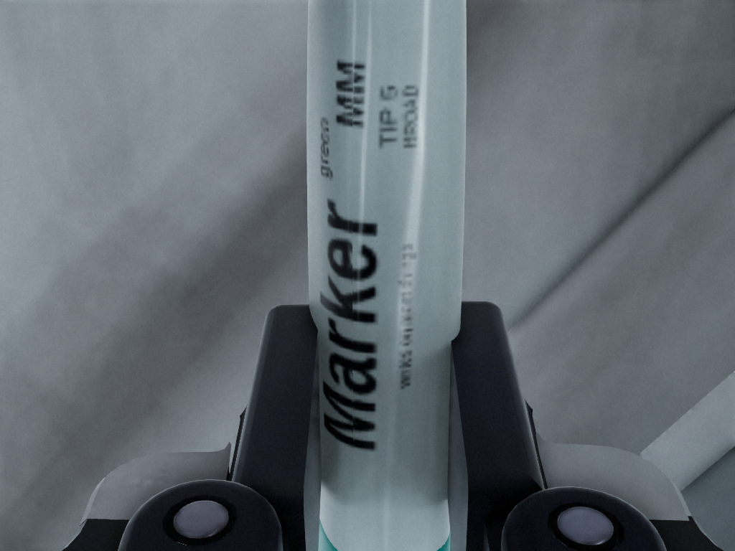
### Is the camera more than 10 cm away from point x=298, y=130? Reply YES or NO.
YES

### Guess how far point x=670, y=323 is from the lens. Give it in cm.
17.2

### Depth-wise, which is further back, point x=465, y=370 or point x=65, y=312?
point x=65, y=312

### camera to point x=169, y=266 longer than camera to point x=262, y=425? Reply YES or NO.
YES

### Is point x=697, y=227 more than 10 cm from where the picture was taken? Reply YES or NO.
YES

